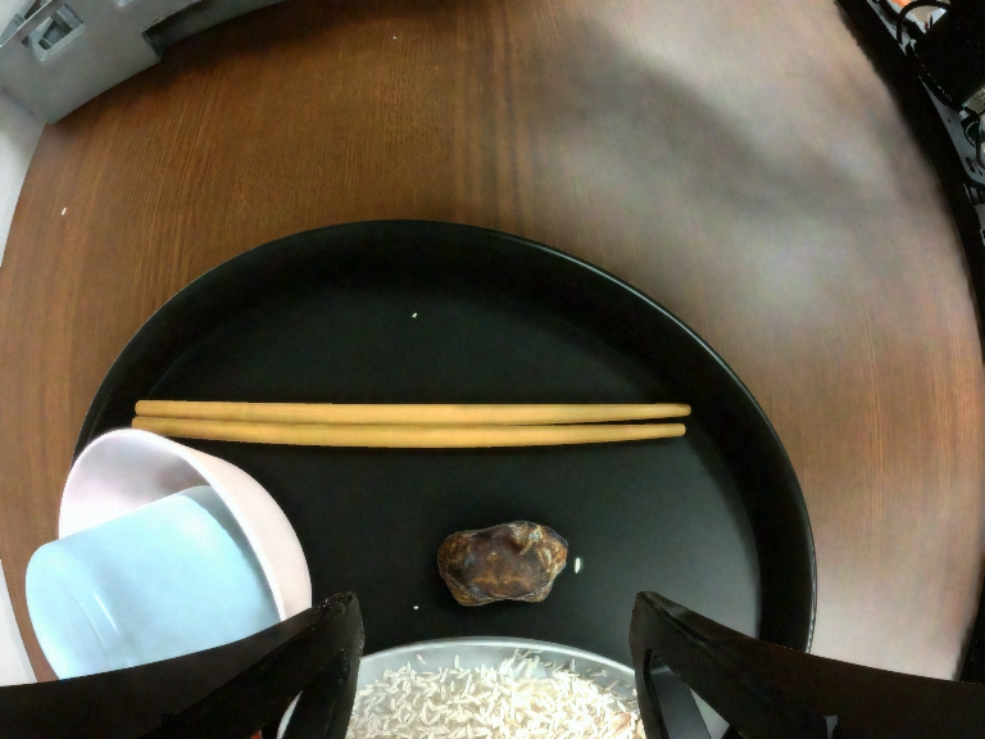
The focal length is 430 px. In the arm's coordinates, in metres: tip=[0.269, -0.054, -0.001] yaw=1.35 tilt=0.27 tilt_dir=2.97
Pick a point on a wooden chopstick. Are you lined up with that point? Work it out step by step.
Wooden chopstick: pixel (304, 436)
Where the gripper would land: (496, 556)
Error right in the image: about -0.071 m
Error up in the image: about 0.036 m
Image right, in the arm's axes = (cos(yaw), sin(yaw)) = (cos(1.35), sin(1.35)) = (0.219, 0.976)
Image up, in the arm's axes = (-sin(yaw), cos(yaw)) = (-0.976, 0.219)
Move = error right * image right + error up * image up = -0.071 * (0.219, 0.976) + 0.036 * (-0.976, 0.219) = (-0.051, -0.061) m
Goal = tip + move = (0.269, -0.054) + (-0.051, -0.061) = (0.218, -0.115) m
Length of the move = sqrt((-0.051)^2 + (-0.061)^2) = 0.080 m
Lined up (within 0.02 m)? 0.080 >= 0.02, so no
